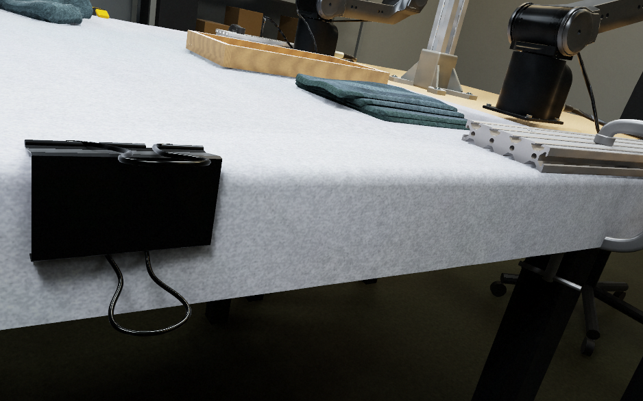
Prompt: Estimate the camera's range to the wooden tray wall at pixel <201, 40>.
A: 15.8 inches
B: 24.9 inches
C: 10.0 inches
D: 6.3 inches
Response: B

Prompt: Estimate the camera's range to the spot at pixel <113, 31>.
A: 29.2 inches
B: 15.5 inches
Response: A

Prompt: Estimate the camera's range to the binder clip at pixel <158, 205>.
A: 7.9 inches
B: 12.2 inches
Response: A

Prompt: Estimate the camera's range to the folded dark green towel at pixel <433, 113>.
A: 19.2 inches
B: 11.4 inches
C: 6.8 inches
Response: A

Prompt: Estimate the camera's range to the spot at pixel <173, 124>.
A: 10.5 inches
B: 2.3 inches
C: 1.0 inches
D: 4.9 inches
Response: A

